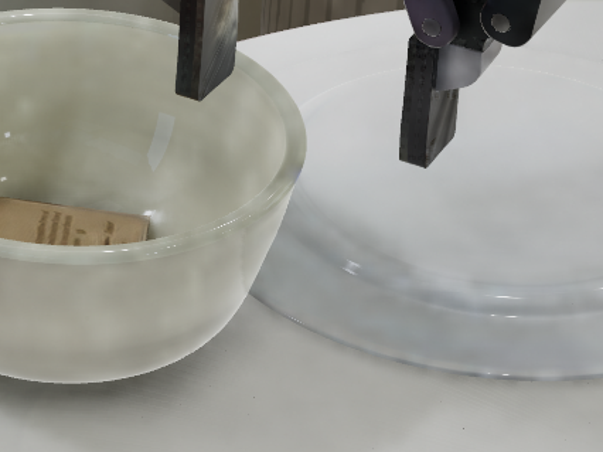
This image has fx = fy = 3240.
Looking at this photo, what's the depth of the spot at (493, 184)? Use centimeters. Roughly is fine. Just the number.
99
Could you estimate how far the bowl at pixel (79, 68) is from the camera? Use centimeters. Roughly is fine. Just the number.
96
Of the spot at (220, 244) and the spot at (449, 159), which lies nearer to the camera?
spot at (220, 244)
